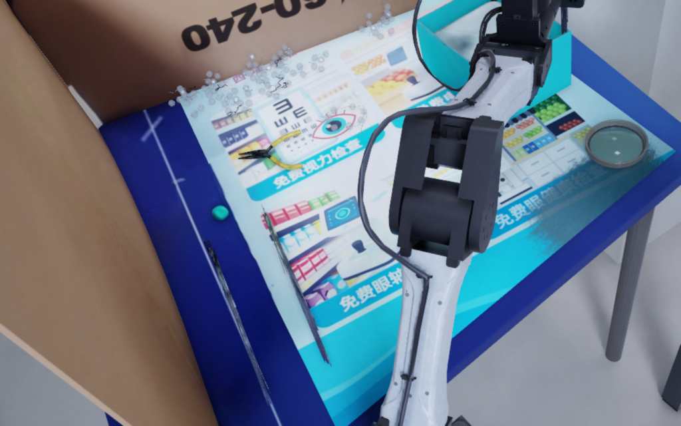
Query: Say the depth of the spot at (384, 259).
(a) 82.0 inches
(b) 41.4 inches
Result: b
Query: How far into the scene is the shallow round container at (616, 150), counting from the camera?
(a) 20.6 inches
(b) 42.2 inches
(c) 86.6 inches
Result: b
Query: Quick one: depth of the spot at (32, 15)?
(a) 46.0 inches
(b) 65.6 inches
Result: a
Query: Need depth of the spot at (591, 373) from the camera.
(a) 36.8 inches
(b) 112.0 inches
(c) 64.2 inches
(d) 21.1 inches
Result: c
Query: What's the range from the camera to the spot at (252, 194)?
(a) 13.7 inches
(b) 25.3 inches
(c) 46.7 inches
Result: c
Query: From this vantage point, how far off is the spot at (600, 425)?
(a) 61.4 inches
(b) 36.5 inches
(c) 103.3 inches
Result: a
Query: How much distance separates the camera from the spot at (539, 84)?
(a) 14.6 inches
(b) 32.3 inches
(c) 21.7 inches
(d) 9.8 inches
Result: b
